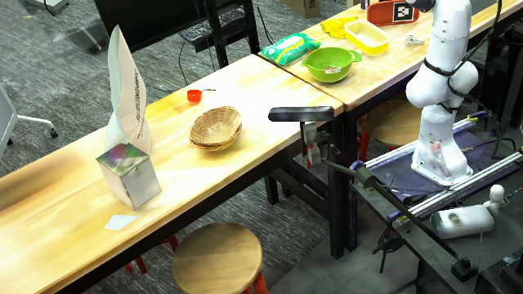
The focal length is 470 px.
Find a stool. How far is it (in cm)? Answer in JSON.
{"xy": [221, 260], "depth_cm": 172.3}
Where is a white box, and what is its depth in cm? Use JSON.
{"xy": [138, 182], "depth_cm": 147.6}
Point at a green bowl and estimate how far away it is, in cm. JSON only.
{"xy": [340, 57], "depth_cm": 198.8}
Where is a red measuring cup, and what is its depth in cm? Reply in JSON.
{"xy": [191, 96], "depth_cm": 191.7}
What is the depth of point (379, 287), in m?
2.284
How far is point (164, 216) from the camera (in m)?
1.491
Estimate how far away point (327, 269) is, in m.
2.396
